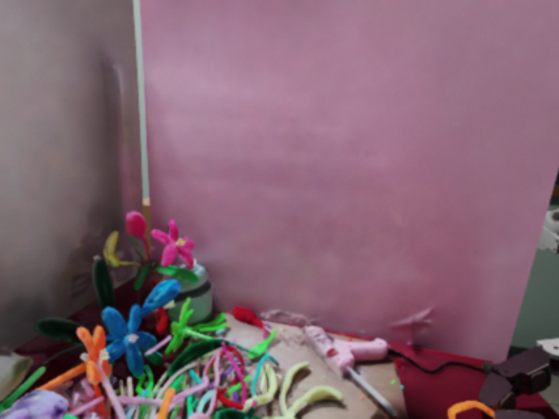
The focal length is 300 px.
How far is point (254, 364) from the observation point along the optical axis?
46.5cm

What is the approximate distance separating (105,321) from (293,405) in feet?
0.84

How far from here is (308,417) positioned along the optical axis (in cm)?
38.3

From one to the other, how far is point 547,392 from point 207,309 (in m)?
1.87

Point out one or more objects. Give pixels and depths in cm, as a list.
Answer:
- green plant (200, 348): 43.7 cm
- pink flowers (172, 231): 52.6 cm
- blue flower (140, 338): 40.7 cm
- pink hot glue gun (322, 346): 48.5 cm
- orange flower (100, 354): 33.5 cm
- orange strand (462, 405): 34.7 cm

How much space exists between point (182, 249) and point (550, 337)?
2.11m

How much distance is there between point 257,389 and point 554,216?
695mm

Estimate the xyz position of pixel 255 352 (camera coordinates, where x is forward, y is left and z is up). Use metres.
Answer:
(0.477, 0.038, -0.224)

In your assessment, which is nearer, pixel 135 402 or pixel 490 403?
pixel 135 402

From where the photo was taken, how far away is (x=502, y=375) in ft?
1.32

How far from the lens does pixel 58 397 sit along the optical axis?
0.24 metres

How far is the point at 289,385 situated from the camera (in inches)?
16.45

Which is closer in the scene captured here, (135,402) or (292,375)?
(135,402)

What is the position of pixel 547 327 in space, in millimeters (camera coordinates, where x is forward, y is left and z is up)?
(1671, -1451, -641)

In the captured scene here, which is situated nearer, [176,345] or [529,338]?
[176,345]

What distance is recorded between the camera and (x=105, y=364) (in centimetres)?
34.9

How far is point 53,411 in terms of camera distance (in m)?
0.23

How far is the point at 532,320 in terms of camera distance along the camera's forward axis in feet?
5.49
